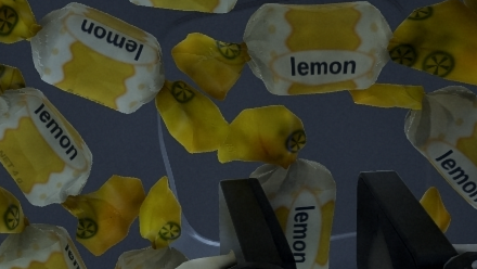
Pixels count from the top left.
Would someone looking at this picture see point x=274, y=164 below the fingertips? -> No.
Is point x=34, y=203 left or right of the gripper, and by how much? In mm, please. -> Left: 52 mm.
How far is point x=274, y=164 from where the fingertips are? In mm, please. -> ~12 mm.
